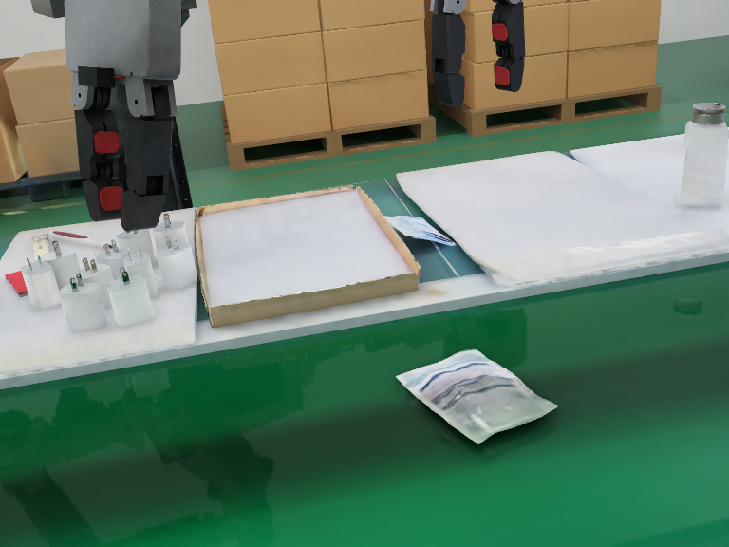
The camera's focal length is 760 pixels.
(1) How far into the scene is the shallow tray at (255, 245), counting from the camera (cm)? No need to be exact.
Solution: about 103 centimeters
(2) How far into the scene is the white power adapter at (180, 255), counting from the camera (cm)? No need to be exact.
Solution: about 92 centimeters
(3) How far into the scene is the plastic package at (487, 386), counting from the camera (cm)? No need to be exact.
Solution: about 70 centimeters
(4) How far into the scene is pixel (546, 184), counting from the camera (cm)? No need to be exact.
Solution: about 116 centimeters
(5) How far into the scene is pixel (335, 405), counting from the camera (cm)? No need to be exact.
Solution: about 73 centimeters
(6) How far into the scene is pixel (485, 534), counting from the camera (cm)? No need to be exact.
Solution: about 56 centimeters
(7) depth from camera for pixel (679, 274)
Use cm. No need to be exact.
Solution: about 90 centimeters
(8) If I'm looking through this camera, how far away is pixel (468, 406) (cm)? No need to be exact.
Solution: about 68 centimeters
